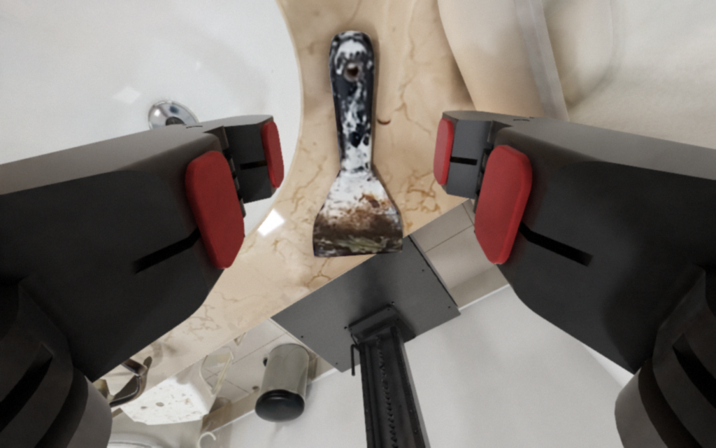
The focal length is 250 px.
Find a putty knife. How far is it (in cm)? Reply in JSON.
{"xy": [350, 210], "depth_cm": 25.1}
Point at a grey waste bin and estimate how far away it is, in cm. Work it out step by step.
Pixel: (287, 407)
Edges: (262, 379), (306, 385)
Size in the image = √((306 − 262)² + (385 − 379)²) = 44 px
Real size ≈ 23.6 cm
Depth = focal length × real size ÷ size in the image = 250 × 23.6 ÷ 44 = 134.1 cm
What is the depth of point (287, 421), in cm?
134.8
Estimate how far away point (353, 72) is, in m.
0.18
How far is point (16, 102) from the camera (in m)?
0.27
